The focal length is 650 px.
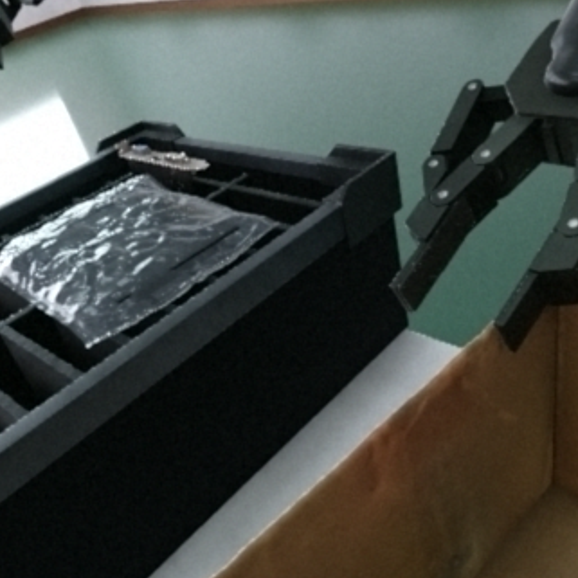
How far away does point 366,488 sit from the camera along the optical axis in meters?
0.253

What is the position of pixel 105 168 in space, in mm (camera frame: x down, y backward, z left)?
(-121, -659, 185)

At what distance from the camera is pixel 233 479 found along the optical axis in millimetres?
443

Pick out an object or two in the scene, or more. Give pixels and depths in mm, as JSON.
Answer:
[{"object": "plastic package", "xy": [89, 278], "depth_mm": 443}]

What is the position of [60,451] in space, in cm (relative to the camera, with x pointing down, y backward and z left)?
(8.4, -33.3, 11.9)

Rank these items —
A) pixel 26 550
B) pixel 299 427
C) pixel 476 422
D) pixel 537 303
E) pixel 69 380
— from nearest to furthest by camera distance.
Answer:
pixel 537 303 → pixel 476 422 → pixel 26 550 → pixel 69 380 → pixel 299 427

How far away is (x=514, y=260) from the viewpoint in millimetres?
1893

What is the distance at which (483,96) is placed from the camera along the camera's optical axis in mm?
318

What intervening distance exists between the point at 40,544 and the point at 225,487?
0.133 m

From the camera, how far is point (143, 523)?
39.1cm

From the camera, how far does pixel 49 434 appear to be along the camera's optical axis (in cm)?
32.6

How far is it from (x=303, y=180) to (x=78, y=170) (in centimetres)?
23.6

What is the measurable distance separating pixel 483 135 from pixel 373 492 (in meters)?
0.184

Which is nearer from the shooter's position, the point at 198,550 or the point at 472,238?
the point at 198,550

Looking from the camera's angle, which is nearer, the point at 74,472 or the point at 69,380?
the point at 74,472

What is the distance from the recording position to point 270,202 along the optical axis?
21.81 inches

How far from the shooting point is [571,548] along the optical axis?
35.4 centimetres

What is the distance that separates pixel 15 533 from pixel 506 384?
260 millimetres
